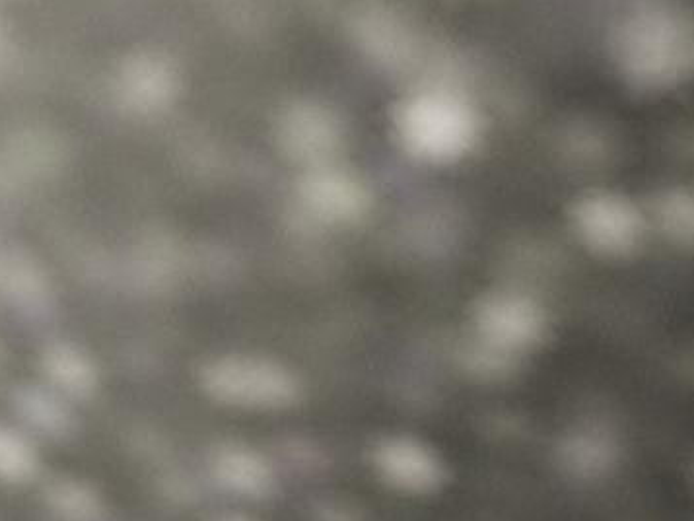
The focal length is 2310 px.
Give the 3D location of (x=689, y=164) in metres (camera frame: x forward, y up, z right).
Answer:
(3.112, 0.130, 0.461)

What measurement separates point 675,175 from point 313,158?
1.699ft

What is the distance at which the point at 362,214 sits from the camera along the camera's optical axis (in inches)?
130.10

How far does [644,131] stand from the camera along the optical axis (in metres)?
3.109

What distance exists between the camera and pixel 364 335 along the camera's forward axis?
3.400 metres

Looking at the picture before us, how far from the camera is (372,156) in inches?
128.16

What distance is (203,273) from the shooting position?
11.273ft

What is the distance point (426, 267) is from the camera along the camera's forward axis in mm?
3313

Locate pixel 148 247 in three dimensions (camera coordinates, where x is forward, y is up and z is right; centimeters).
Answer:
(344.5, 1.9, -29.6)

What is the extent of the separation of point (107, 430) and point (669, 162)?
1040 mm

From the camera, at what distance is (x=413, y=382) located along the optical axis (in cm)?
341.2

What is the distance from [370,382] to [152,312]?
0.351 meters

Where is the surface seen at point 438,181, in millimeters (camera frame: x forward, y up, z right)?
(3242, 111, 128)

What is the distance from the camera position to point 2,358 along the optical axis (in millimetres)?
3628

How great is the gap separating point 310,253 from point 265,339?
0.173 m

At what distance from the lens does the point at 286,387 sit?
3487 millimetres

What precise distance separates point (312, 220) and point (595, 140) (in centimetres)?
44.8
